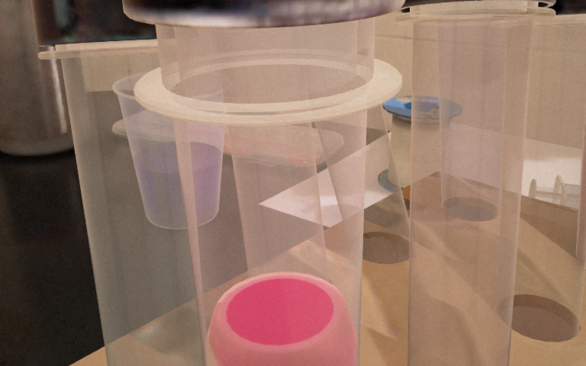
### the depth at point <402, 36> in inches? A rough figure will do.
approximately 29 inches

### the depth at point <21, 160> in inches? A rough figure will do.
approximately 18 inches

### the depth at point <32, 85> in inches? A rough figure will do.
approximately 18 inches

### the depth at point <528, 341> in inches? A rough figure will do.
approximately 6 inches

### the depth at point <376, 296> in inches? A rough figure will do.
approximately 7 inches

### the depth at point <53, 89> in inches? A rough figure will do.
approximately 18 inches

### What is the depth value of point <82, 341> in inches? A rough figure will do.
approximately 11 inches

